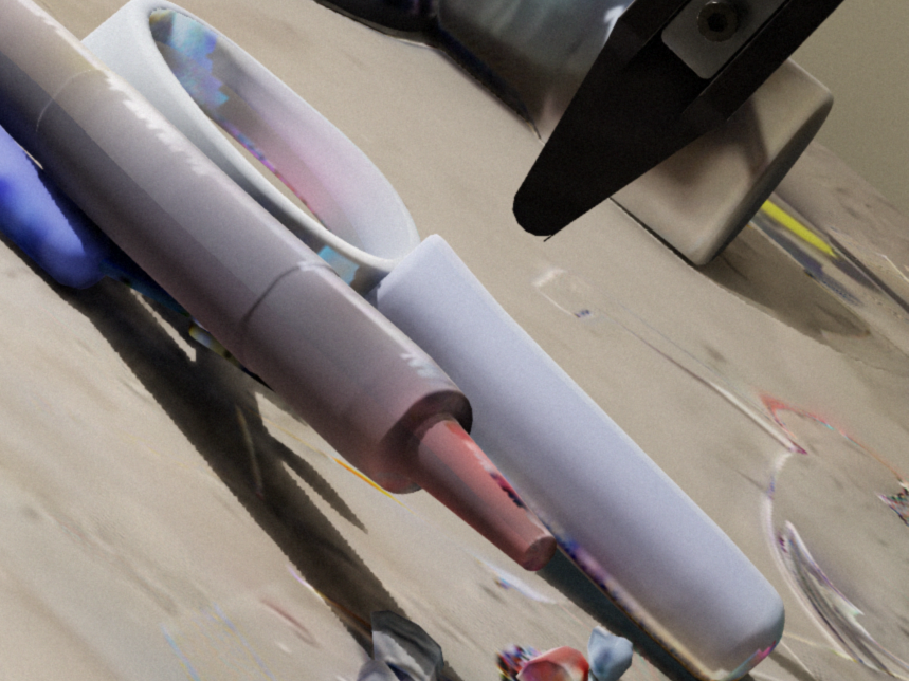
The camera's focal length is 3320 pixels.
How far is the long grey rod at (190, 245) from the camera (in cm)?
44.8
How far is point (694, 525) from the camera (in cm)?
49.8
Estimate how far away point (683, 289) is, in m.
0.73
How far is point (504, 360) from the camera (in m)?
0.49
